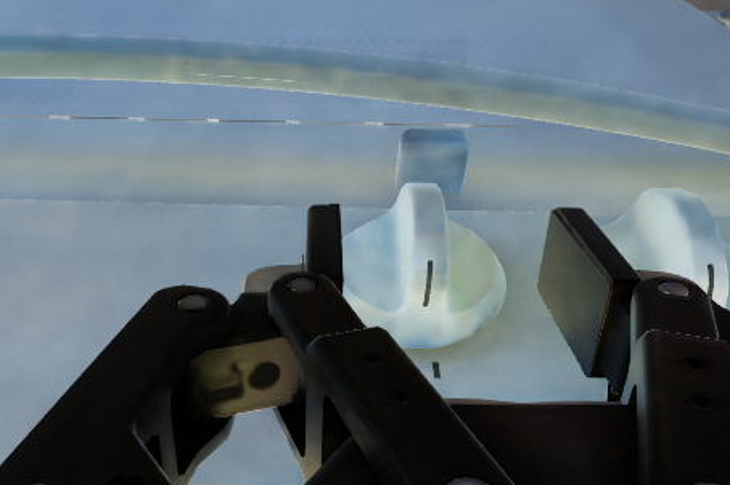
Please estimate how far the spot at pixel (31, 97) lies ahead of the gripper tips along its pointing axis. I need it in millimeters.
216 millimetres

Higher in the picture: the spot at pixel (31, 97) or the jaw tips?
the spot at pixel (31, 97)

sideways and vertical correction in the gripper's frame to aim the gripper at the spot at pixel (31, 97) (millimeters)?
173 millimetres left, 25 millimetres down

